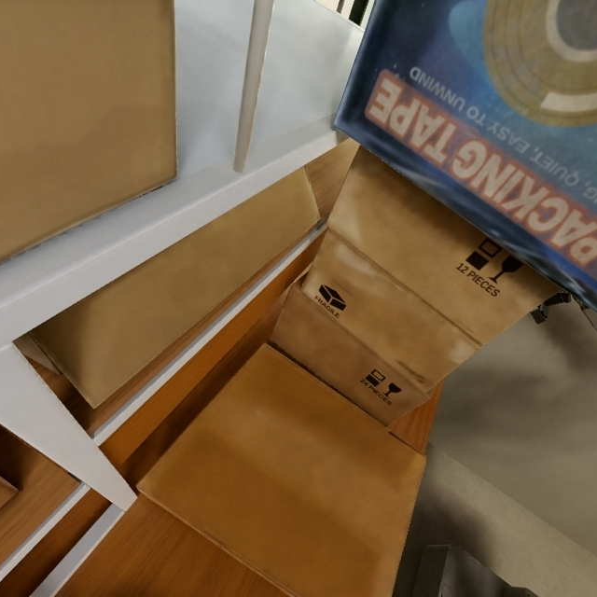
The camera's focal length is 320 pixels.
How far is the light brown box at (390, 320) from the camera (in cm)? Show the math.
True span ≈ 30.0 cm
Edges: (313, 261), (454, 369)
Span in the image = sqrt((454 - 313)^2 + (369 - 261)^2) = 178 px
Distance from the camera = focal length * true span / span in the image = 320 * 30.0 / 178 = 53.9 cm
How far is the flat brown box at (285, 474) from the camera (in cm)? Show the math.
True span ≈ 44.8 cm
Edges: (198, 414), (401, 555)
Span in the image = sqrt((401 - 198)^2 + (555 - 414)^2) = 247 px
Distance from the camera = focal length * true span / span in the image = 320 * 44.8 / 247 = 58.0 cm
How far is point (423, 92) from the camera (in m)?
0.30
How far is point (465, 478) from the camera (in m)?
1.87
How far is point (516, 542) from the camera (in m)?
1.75
